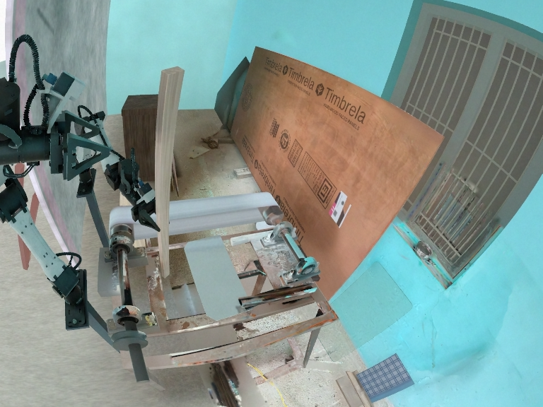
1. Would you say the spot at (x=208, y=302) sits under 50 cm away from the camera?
No
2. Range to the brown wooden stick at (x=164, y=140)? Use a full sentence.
As far as I can tell, the brown wooden stick at (x=164, y=140) is 41.3 cm from the camera.
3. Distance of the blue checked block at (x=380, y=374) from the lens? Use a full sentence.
The estimated depth of the blue checked block at (x=380, y=374) from the camera is 114.2 cm.
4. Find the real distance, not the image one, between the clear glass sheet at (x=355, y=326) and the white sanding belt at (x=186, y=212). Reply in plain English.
Straight-line distance, the clear glass sheet at (x=355, y=326) to the white sanding belt at (x=186, y=212): 116.2 cm.
